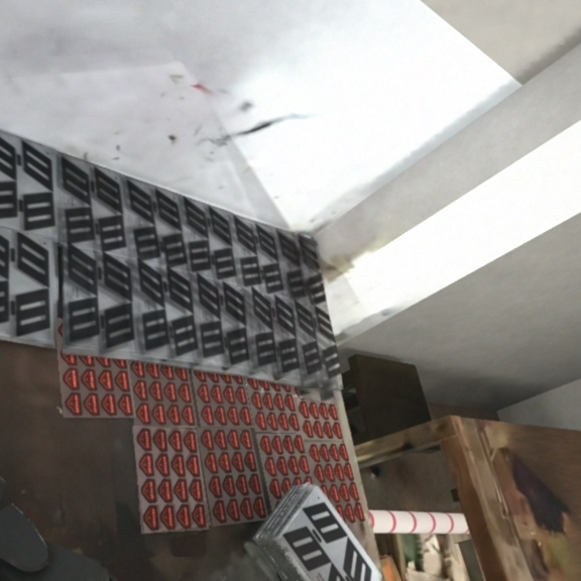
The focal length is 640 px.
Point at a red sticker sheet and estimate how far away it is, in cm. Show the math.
Pixel: (271, 417)
Opposite edges: (268, 382), (278, 432)
Apparent size = sqrt((278 - 268)^2 + (432 - 382)^2) = 51 px
True size: about 10.0 cm
Distance from the camera = focal length * true size / apparent size = 640 * 10.0 / 51 = 125.5 cm
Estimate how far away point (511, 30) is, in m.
1.112
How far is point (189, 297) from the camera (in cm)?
121.8
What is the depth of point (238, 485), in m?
1.102
